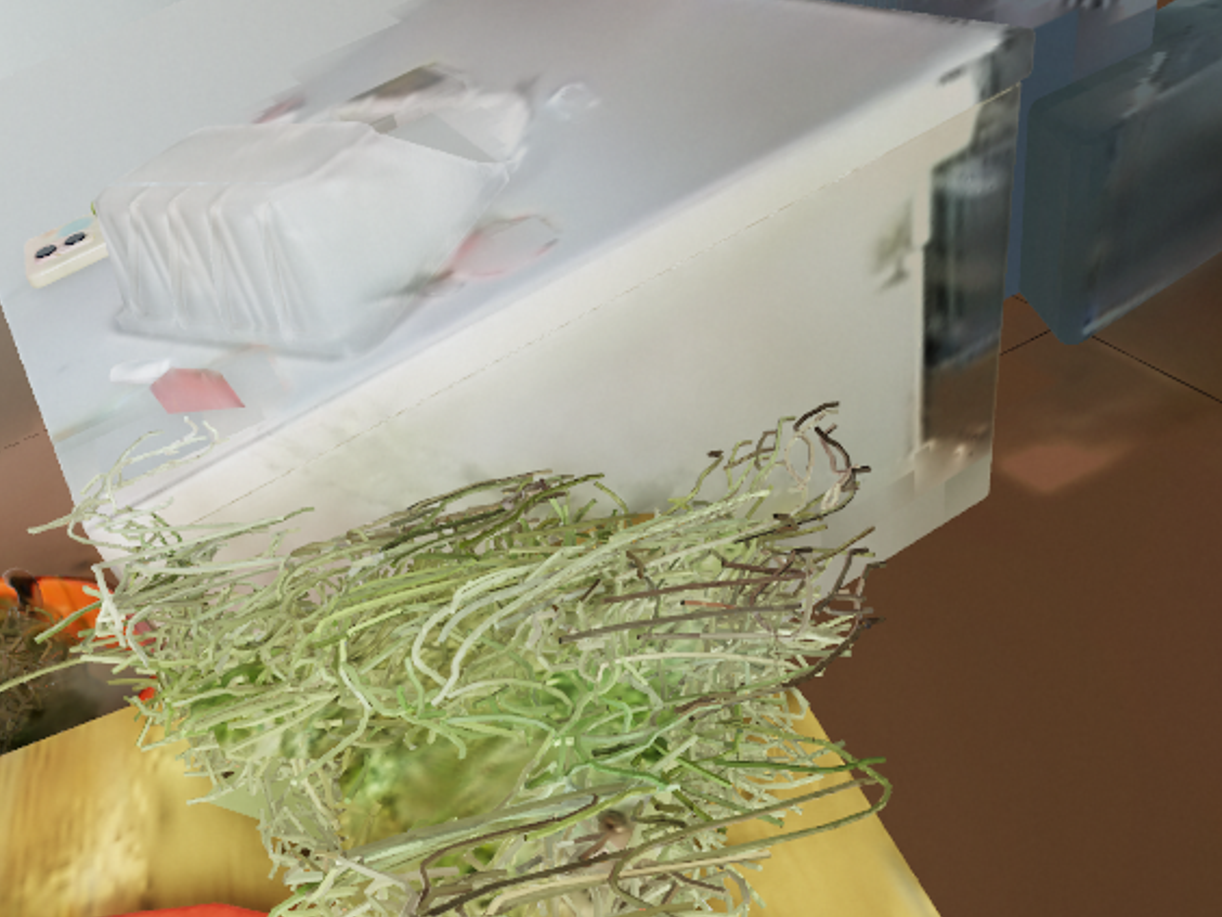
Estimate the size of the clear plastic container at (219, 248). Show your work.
True span ~ 22.2 cm
Edge pixels: (93, 208), (452, 250)
Apparent span = sqrt((452 - 93)**2 + (250 - 208)**2) = 361 px
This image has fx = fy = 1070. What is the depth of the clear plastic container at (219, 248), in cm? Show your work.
Depth = focal length * true span / apparent span = 1070 * 22.2 / 361 = 65.8 cm
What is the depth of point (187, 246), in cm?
63.9
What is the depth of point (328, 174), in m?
0.601
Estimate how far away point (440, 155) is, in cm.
67.7
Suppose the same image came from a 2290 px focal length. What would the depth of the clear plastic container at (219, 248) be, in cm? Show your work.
Depth = focal length * true span / apparent span = 2290 * 22.2 / 361 = 140.8 cm
